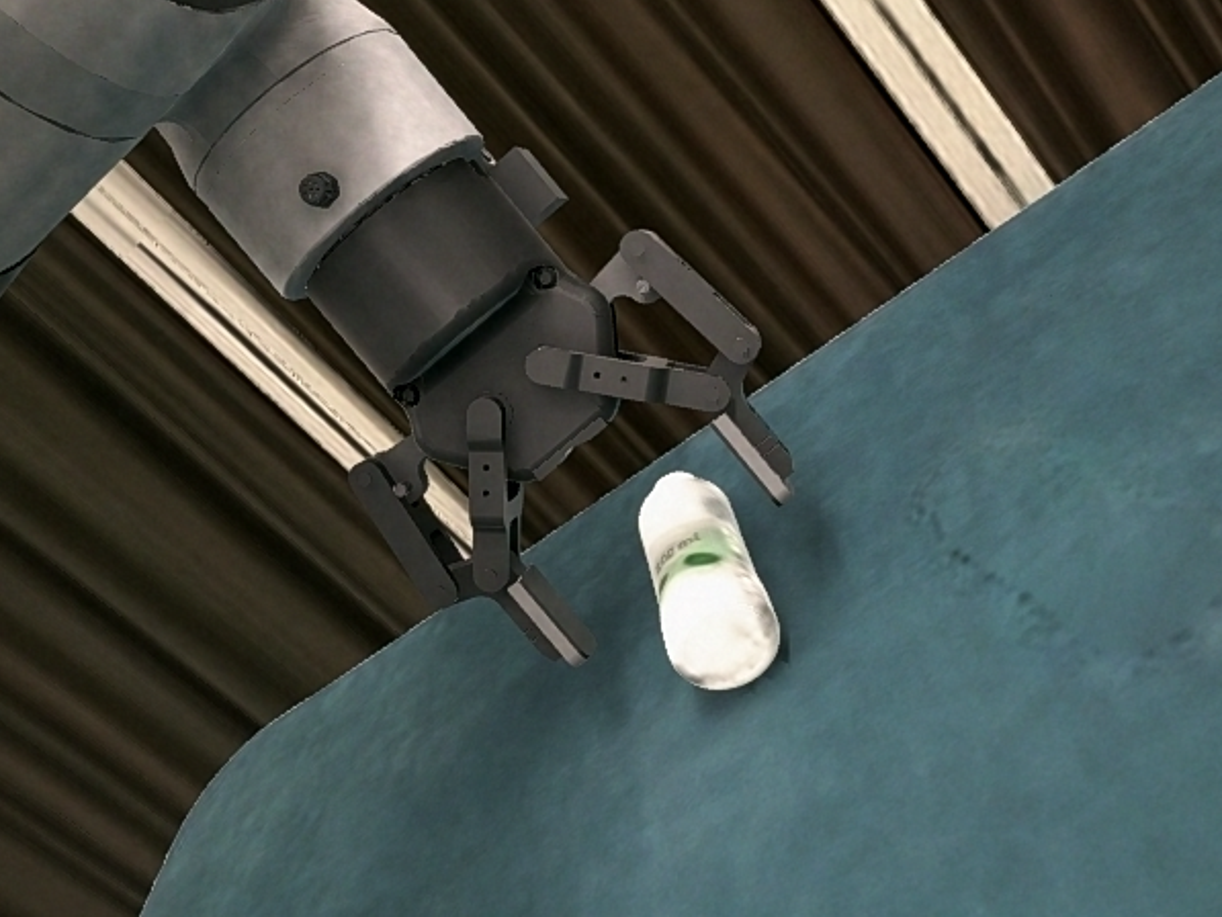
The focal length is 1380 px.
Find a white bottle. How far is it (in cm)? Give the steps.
Location: (703, 533)
Edges: (657, 598), (753, 567)
Size in the image = √((753 − 657)² + (598 − 567)²) = 101 px
Physical size ≈ 3.5 cm
Depth = focal length × physical size / size in the image = 1380 × 3.5 / 101 = 47.8 cm
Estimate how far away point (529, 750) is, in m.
0.537
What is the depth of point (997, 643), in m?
0.401
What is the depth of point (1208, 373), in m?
0.423
